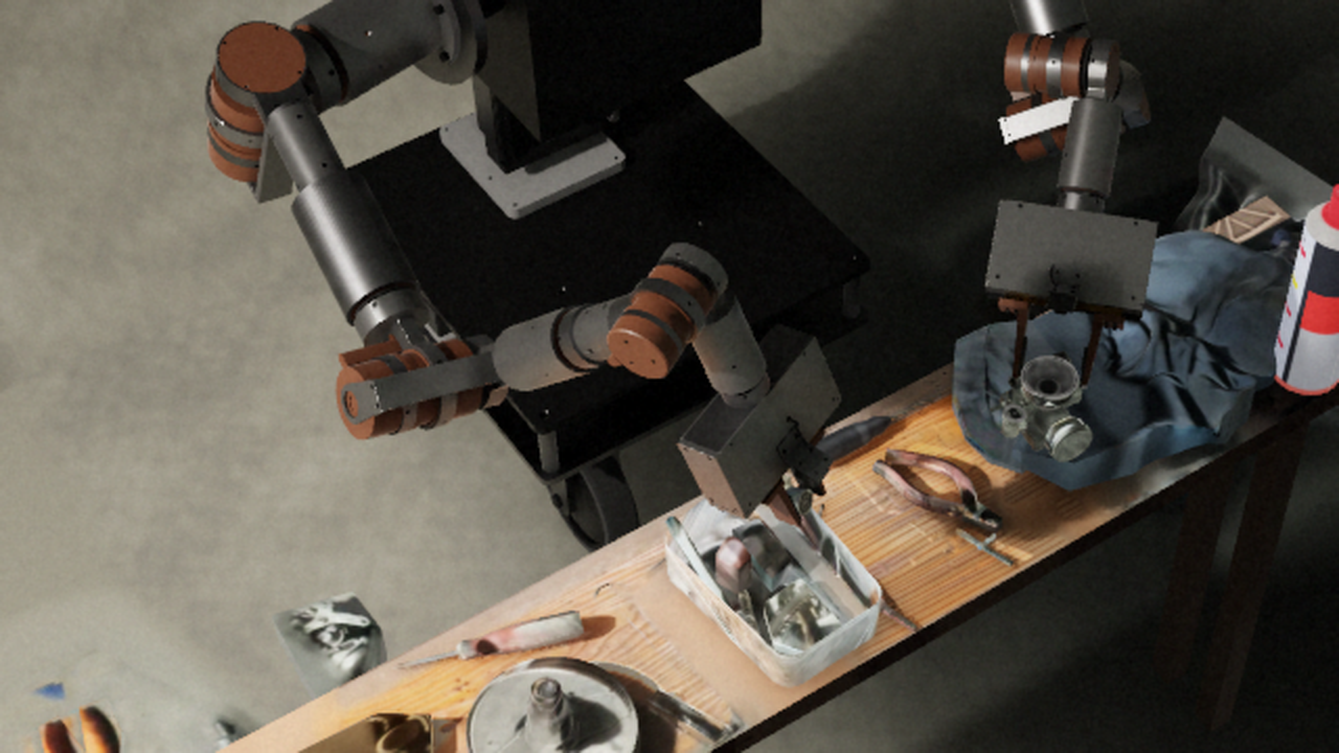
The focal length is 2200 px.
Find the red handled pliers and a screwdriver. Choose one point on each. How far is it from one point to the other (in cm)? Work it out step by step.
Red handled pliers: at (992, 521), depth ~ 205.8 cm
Screwdriver: at (555, 626), depth ~ 198.2 cm
Gap across the image ~ 41.5 cm
Depth gap = 205.8 - 198.2 = 7.6 cm
Distance = sqrt(gap across the image**2 + depth gap**2) = sqrt(41.5**2 + 7.6**2) = 42.2 cm
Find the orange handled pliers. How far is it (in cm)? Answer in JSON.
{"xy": [99, 735], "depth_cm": 264.2}
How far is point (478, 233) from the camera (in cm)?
268.7
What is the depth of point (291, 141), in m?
2.000
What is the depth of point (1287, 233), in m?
2.321
